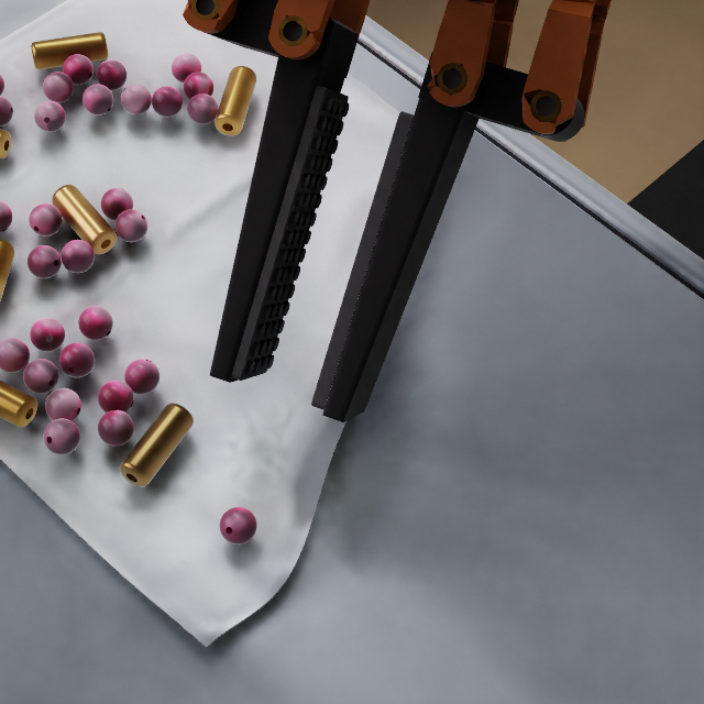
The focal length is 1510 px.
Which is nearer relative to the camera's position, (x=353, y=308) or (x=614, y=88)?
(x=353, y=308)

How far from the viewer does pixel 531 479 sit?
33.4 centimetres

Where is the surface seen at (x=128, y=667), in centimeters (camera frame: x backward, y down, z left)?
(-30.6, 6.4, 4.5)

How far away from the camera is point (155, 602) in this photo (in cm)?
31.3

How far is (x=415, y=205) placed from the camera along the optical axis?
302mm

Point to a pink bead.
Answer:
(231, 523)

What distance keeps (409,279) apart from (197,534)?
0.070 meters

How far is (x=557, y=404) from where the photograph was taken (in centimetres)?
34.6

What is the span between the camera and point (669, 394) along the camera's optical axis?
0.349 metres

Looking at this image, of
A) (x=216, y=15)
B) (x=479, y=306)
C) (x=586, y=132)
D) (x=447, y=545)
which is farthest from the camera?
(x=586, y=132)

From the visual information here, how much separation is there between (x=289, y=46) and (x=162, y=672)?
128 mm

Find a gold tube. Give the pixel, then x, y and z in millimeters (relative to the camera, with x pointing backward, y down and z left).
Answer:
(92, 232), at (-360, -28, 62)

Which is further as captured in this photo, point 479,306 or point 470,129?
point 479,306

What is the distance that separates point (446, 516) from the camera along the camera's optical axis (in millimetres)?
328

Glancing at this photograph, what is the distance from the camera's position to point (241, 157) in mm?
386

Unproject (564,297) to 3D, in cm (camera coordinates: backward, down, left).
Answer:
(-36.5, -1.3, -5.1)

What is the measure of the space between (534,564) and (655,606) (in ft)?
0.087

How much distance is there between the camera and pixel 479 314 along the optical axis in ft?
1.184

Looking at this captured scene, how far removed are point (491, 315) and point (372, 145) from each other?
6.0 centimetres
